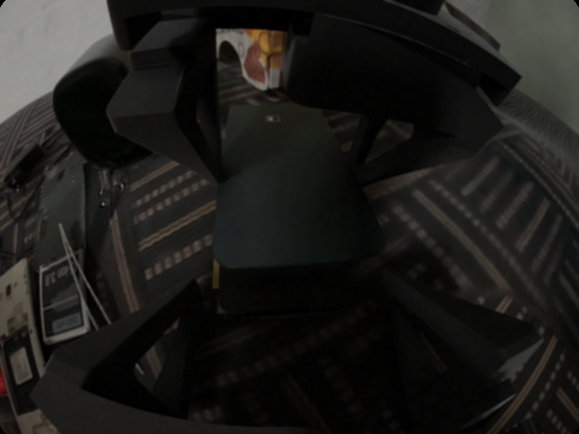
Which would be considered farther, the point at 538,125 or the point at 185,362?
the point at 538,125

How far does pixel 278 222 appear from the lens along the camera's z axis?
10.1 centimetres

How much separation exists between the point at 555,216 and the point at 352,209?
196mm

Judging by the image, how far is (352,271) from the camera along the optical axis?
0.405 feet

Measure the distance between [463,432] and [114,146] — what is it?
0.256 metres

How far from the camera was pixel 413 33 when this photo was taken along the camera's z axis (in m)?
0.034

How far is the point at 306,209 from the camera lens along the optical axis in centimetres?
10.7

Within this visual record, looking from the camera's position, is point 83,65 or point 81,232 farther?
point 81,232

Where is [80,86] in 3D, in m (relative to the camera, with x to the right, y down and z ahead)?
(-0.133, -0.083, 0.100)

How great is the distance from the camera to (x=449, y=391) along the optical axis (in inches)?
2.05

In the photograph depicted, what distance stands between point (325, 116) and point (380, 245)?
151 millimetres

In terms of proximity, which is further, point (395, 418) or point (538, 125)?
point (538, 125)

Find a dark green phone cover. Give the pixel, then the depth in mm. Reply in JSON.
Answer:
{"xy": [281, 153], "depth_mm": 135}

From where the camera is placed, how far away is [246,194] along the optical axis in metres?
0.111

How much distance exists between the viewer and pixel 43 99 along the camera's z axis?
0.271 m

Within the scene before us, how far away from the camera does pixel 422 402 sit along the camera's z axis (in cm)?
6.5

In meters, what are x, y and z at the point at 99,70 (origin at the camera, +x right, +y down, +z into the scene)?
(-0.119, -0.091, 0.102)

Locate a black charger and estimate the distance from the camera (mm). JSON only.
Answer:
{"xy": [15, 167], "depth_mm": 154}

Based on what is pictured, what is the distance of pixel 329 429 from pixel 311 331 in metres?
0.050
